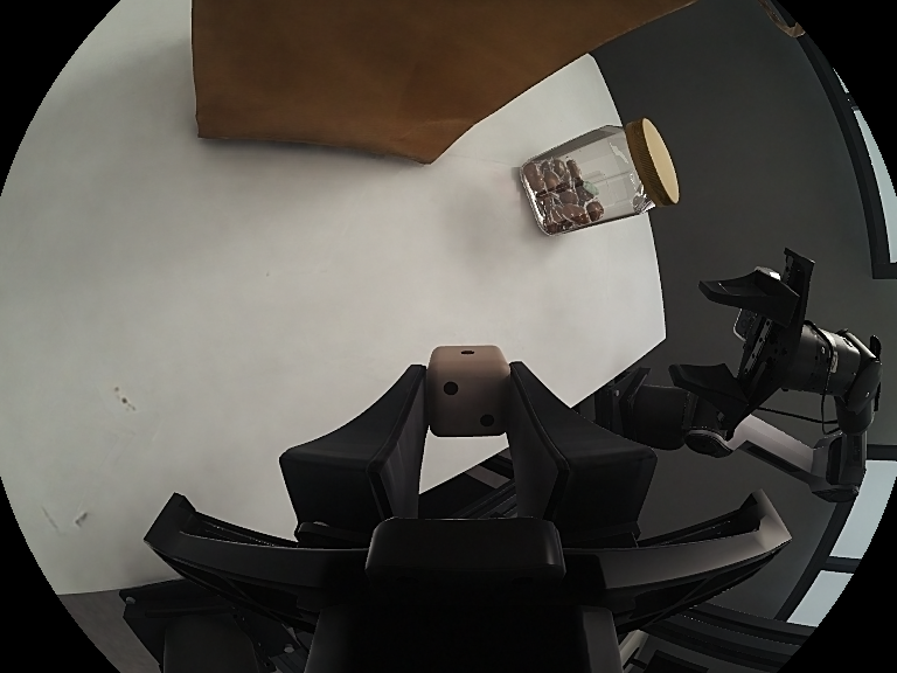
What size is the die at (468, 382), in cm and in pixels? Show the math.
True span ≈ 3.6 cm
Endpoints: (468, 345), (468, 436)
Span in pixels = 436 − 345 = 91 px
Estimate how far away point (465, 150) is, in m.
0.29
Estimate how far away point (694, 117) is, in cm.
75.0
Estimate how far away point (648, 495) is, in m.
1.25
